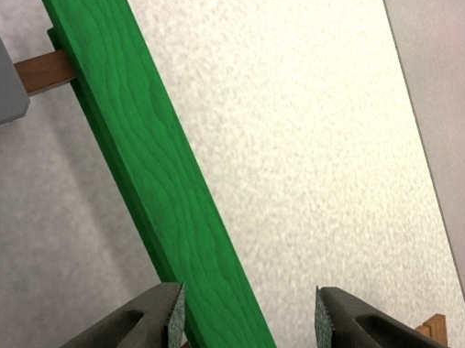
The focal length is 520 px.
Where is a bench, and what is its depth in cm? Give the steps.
Position in the image: (138, 103)
Edges: (110, 172), (187, 139)
Span in pixels = √((187 - 110)² + (172 - 139)²) = 84 px
Physical span ≈ 2.9 cm
Depth = focal length · physical span / span in pixels = 520 · 2.9 / 84 = 18.0 cm
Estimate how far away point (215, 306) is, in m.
0.189
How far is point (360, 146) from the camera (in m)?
0.361
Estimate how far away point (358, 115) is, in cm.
36.5
